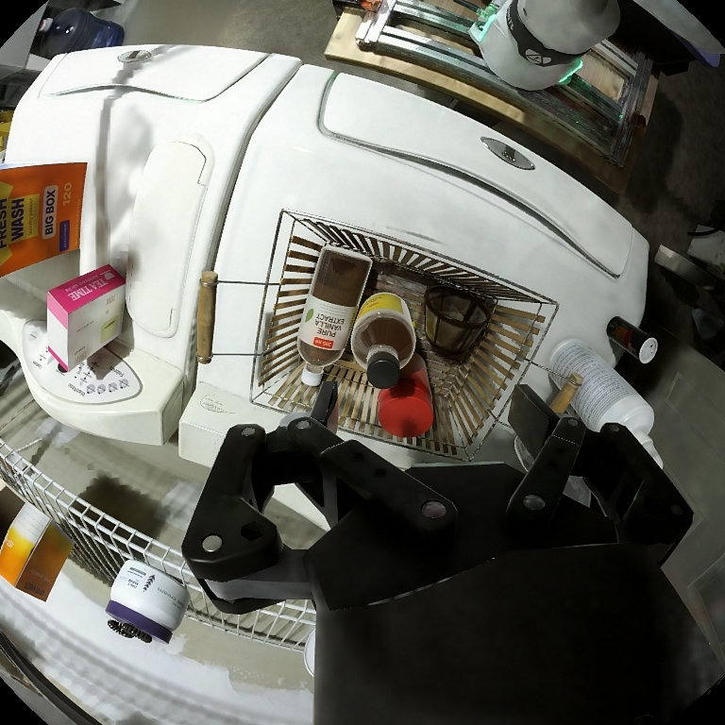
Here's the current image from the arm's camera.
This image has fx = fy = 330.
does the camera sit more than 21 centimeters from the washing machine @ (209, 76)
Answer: Yes.
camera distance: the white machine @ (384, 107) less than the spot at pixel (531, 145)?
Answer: Yes.
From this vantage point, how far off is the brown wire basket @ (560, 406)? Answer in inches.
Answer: That's 14.1 inches.
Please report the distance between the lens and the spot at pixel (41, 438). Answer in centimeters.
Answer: Depth: 58.5 centimeters.
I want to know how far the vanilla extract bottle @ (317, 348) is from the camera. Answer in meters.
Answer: The camera is 0.408 meters from the vanilla extract bottle @ (317, 348).
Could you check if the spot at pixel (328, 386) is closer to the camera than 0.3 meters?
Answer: Yes.
